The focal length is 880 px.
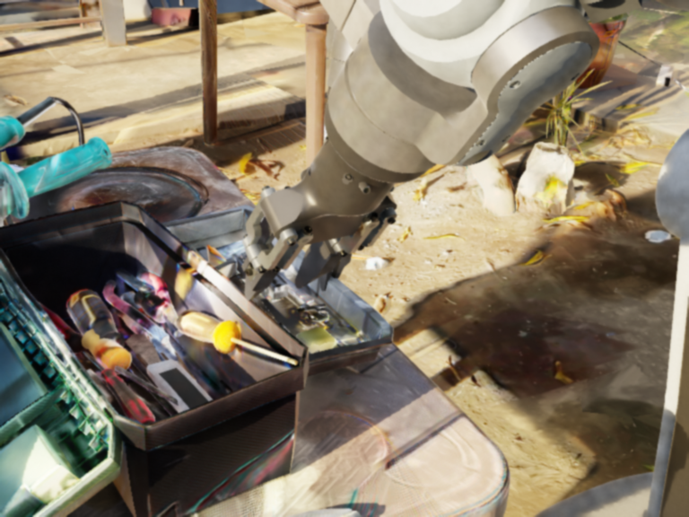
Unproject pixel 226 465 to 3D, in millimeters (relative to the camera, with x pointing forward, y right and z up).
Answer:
(620, -83, -146)

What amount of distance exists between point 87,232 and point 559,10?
0.556 meters

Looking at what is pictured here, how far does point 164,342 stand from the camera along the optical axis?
73.3 cm

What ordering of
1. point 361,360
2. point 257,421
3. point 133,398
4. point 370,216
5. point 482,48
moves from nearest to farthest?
point 482,48
point 370,216
point 257,421
point 133,398
point 361,360

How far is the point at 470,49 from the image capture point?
15.26 inches

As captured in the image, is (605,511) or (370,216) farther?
(605,511)

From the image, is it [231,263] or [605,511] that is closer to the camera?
[231,263]

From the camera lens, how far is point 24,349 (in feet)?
2.227

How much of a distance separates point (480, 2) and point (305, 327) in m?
0.507

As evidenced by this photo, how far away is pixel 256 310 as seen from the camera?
26.76 inches

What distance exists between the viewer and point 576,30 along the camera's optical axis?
0.375 meters

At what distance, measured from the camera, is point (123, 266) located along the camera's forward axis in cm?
85.1

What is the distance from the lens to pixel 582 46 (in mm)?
384

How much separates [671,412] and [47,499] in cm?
74.2

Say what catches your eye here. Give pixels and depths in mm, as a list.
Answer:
- teal electric drill [25, 183]: 934 mm

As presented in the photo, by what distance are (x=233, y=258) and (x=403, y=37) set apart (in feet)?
1.729

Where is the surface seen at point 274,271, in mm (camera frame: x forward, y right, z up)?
(580, -46, -9)

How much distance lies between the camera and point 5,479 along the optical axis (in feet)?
1.809
